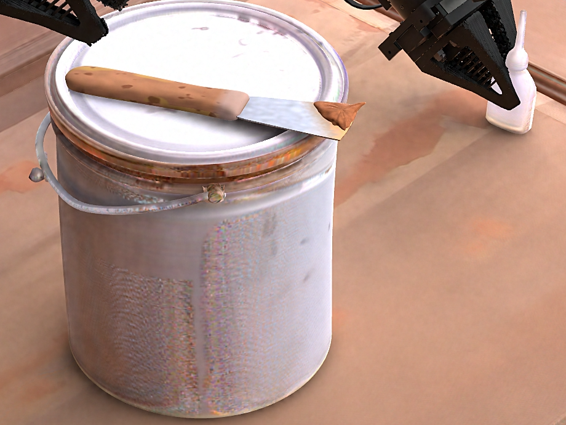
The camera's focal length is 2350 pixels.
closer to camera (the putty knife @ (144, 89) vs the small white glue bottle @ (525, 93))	the putty knife
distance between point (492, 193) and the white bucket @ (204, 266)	1 foot
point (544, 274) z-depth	5 feet
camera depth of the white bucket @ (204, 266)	5 feet
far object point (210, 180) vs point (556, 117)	point (556, 117)
